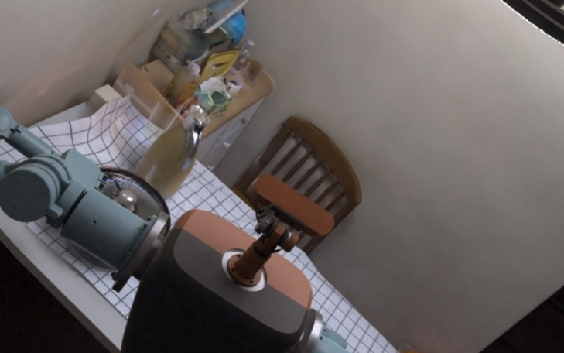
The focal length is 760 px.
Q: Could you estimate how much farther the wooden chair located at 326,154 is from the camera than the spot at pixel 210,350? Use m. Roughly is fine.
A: about 1.5 m
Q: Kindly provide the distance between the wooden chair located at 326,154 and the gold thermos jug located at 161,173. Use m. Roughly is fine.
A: about 0.9 m
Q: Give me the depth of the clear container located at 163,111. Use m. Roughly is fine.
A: about 2.3 m
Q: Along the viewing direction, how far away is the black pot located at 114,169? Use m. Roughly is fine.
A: about 2.0 m
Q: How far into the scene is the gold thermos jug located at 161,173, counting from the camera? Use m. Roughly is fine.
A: about 2.1 m
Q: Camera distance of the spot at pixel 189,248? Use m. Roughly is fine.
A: about 1.3 m
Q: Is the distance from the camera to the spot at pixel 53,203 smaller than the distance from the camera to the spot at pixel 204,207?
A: yep
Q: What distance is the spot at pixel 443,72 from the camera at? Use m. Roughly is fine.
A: about 2.6 m
